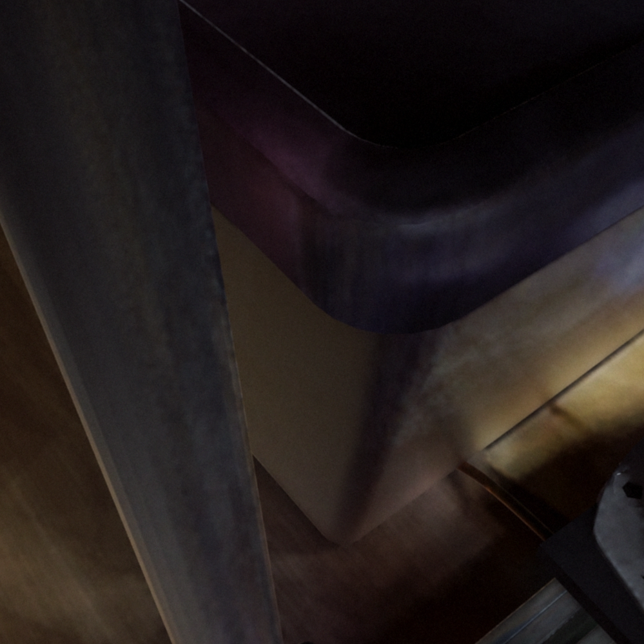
A string stretched from pixel x=138, y=470 to pixel x=65, y=355 would measure 1 in.
Between pixel x=9, y=94 and pixel x=65, y=355, the more distant from the lens is pixel x=65, y=355.
Pixel x=9, y=94 and pixel x=136, y=475 are 3 in apart.
The image puts pixel x=138, y=470 at a depth of 6 in.
Comparing pixel x=343, y=174 with pixel x=601, y=555, the object at greater depth is pixel x=601, y=555.
The camera is separated from pixel x=136, y=475 by 6 in.
The actual distance between pixel x=601, y=555 and pixel x=343, y=174 is close to 9 in.
